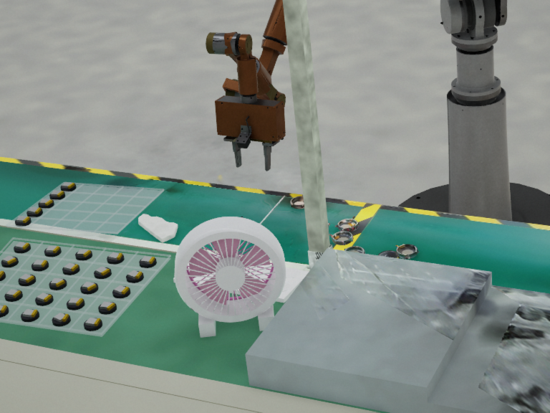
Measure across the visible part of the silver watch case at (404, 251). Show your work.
True size ≈ 5.0 cm
Edge pixels: (396, 251), (418, 251)
Size in the image = 418 − 396 = 22 px
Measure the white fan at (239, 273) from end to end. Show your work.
True size ≈ 22.7 cm
Edge pixels: (174, 281), (285, 269)
Size in the image = √((285 − 174)² + (281 − 269)²) = 112 px
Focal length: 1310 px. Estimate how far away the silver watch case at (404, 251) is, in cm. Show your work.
Depth = focal length × true size ÷ size in the image = 1310 × 5.0 ÷ 22 = 297.7 cm
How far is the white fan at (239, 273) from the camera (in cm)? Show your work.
Depth = focal length × true size ÷ size in the image = 1310 × 22.7 ÷ 112 = 265.5 cm
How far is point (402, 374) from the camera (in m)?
2.406
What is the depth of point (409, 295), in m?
2.636
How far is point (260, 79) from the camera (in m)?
3.060
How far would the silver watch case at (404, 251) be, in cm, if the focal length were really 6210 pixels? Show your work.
Depth = focal length × true size ÷ size in the image = 6210 × 5.0 ÷ 22 = 1411.4 cm
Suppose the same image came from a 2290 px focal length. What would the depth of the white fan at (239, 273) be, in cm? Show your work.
Depth = focal length × true size ÷ size in the image = 2290 × 22.7 ÷ 112 = 464.1 cm
